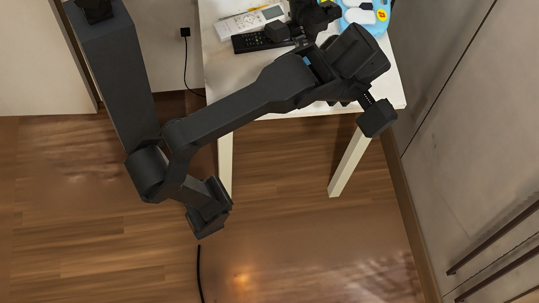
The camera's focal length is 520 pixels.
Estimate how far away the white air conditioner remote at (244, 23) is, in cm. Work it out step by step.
True size ≈ 19.5 cm
Endpoints: (216, 33), (286, 9)
Size in pixels = √((286 − 216)² + (33 − 9)²) = 74 px
Distance = focal length × true size ÷ size in pixels = 520 × 19.5 ÷ 74 = 137.0 cm
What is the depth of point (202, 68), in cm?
196.5
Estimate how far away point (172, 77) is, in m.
1.990
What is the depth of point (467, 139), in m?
1.367
